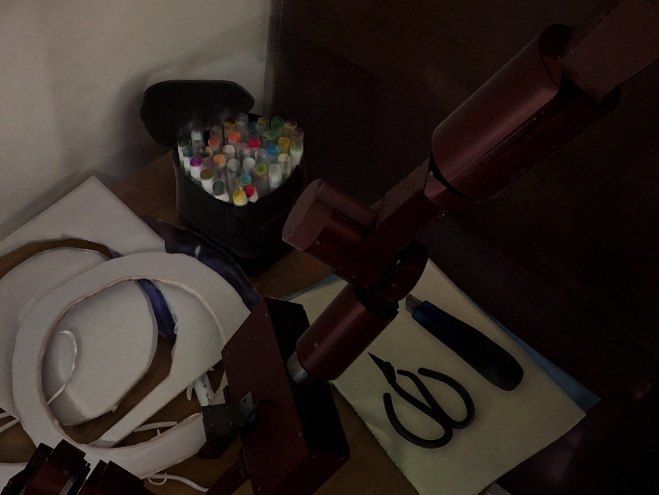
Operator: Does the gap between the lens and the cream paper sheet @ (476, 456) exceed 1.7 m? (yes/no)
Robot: No.
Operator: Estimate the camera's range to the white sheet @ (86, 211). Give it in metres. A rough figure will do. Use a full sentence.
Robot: From the viewpoint of this photo, the white sheet @ (86, 211) is 1.02 m away.
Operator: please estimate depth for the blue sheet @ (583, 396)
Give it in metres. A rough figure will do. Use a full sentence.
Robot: In camera coordinates, the blue sheet @ (583, 396) has a depth of 0.99 m.
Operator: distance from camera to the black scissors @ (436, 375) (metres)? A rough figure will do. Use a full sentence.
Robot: In camera coordinates, the black scissors @ (436, 375) have a depth of 0.97 m.
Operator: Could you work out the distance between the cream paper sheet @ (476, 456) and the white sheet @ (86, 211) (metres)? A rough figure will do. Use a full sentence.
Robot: The real-world distance between the cream paper sheet @ (476, 456) and the white sheet @ (86, 211) is approximately 0.52 m.
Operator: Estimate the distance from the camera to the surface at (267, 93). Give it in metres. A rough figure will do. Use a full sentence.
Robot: The distance between the lens and the surface at (267, 93) is 1.29 m.
